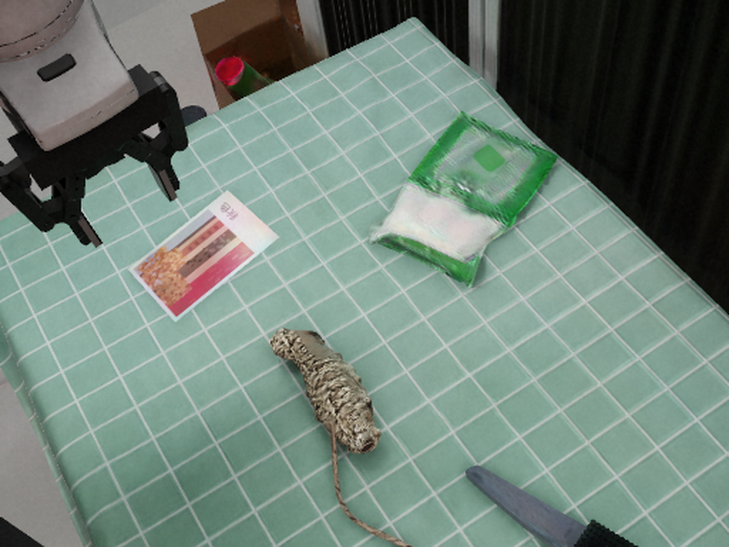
Question: Going by depth from the camera, is point x=661, y=388 the nearer one relative to point x=299, y=211? Return JSON.
Answer: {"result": true}

Question: Is it the case that point x=252, y=381 is closer to the camera than the black grey utensil at x=548, y=524? Return JSON.
Answer: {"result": false}

Question: Find the real distance, not the image one, between point x=674, y=304 and the black grey utensil at x=548, y=524. In centimetres, please. Return JSON.
Answer: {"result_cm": 25.6}

Question: Is it more than 190cm from the camera to point x=373, y=539? Return JSON.
Answer: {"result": false}

Question: Where along the depth axis is point x=674, y=304, counting from the camera in centimetres? Return JSON.
Answer: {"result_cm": 87.0}

Question: Can you measure point x=252, y=381 to point x=353, y=351 in centimetres? Return JSON.
Answer: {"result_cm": 10.3}

Question: depth of point x=353, y=351
In centimetres, please. Return JSON.
Answer: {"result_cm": 88.5}

